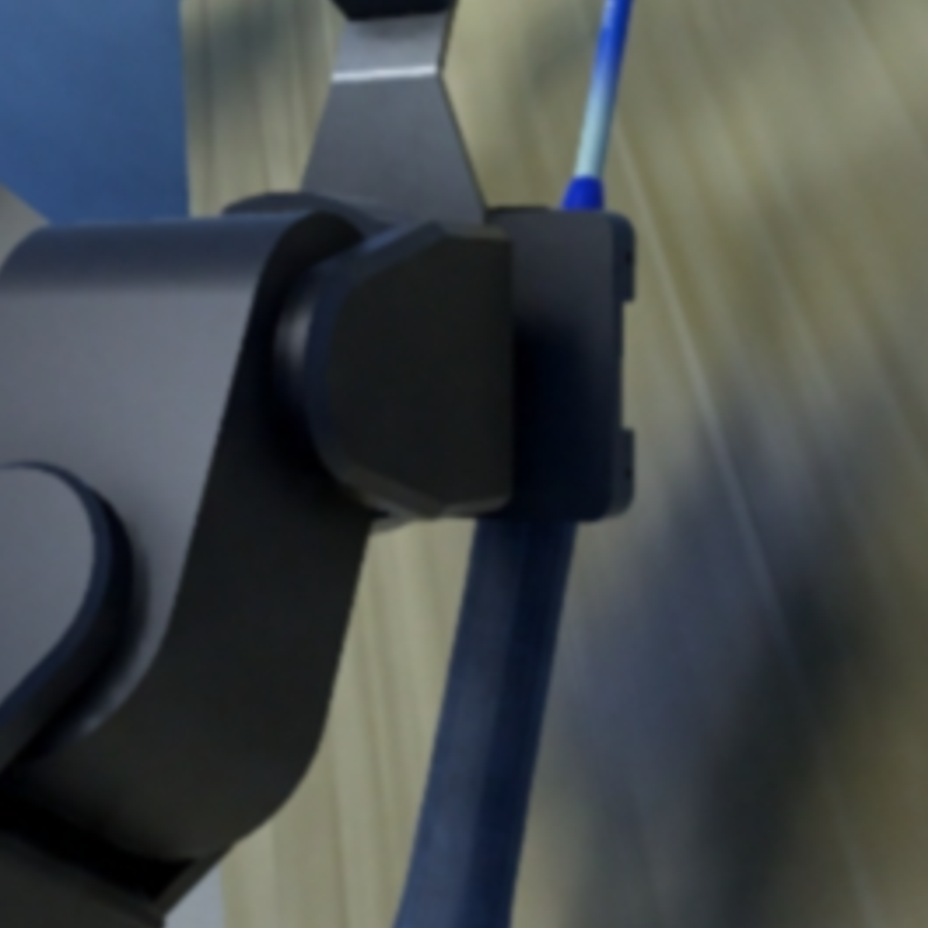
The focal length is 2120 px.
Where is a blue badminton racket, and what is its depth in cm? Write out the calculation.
Position in the image: (471, 852)
Opposite edges: (434, 729), (539, 747)
Span in pixels = sqrt((539 - 434)^2 + (747 - 729)^2) = 107 px
Actual span: about 2.5 cm
Depth = focal length * actual span / span in pixels = 2120 * 2.5 / 107 = 49.5 cm
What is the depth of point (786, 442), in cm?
57.9
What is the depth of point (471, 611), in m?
0.514
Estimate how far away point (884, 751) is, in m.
0.505
